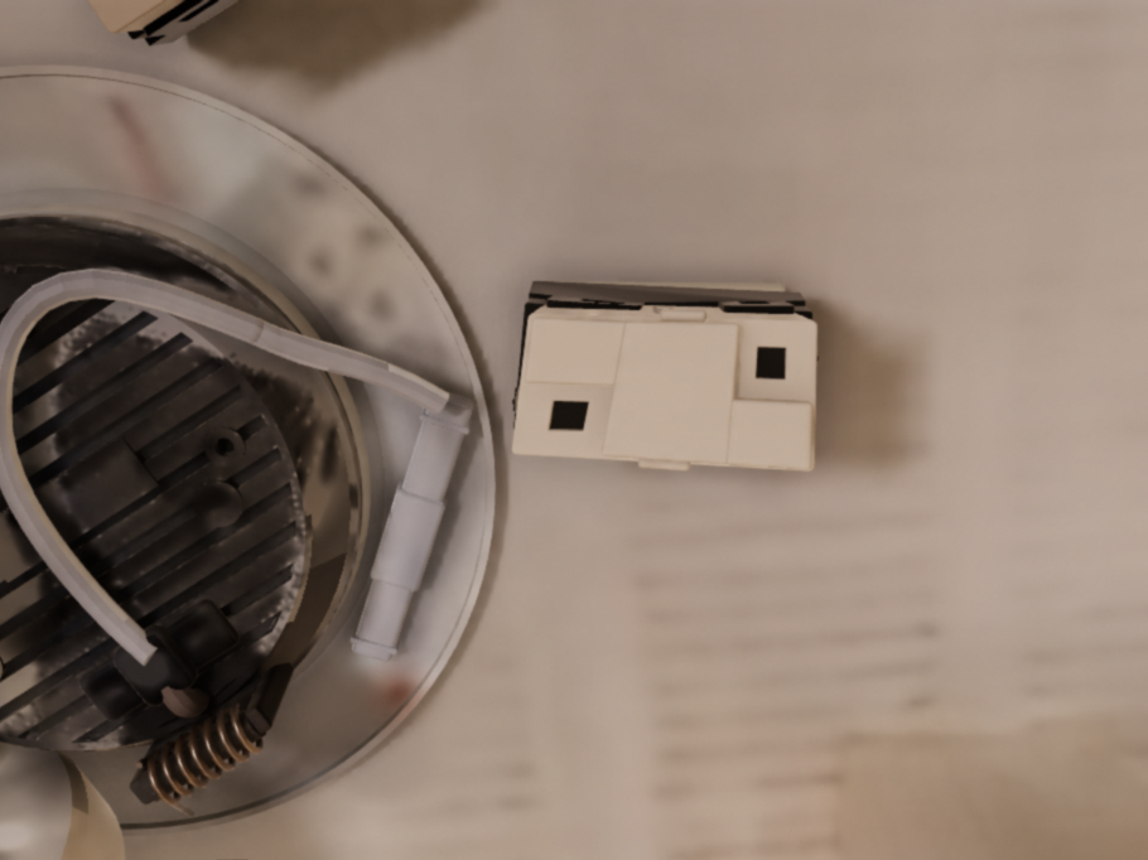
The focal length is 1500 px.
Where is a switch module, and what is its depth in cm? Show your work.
Location: (734, 353)
Endpoints: (518, 374), (816, 377)
Span in the image = sqrt((816 - 518)^2 + (377 - 374)^2) = 298 px
True span: about 3.8 cm
Depth = focal length * true span / span in the image = 1500 * 3.8 / 298 = 19.1 cm
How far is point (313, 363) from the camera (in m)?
0.20
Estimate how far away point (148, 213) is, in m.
0.21
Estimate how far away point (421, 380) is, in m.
0.21
